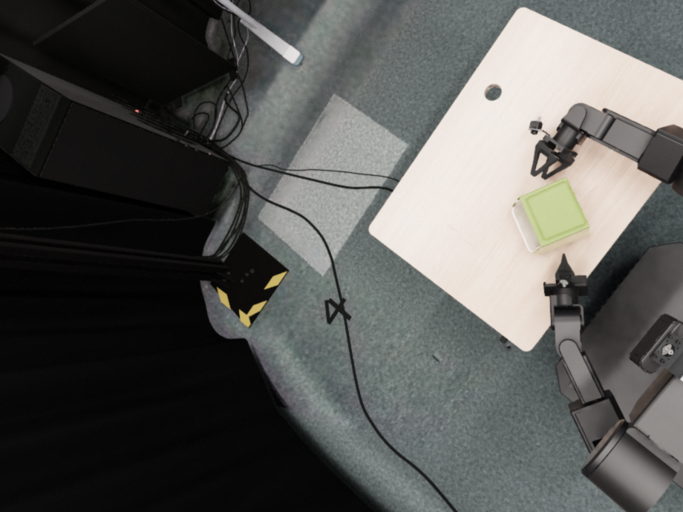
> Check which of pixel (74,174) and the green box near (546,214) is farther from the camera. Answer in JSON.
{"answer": "pixel (74,174)"}
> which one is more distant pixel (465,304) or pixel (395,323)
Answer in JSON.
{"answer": "pixel (395,323)"}
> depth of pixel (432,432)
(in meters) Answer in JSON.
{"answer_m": 2.08}
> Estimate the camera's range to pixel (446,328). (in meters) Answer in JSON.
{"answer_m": 2.09}
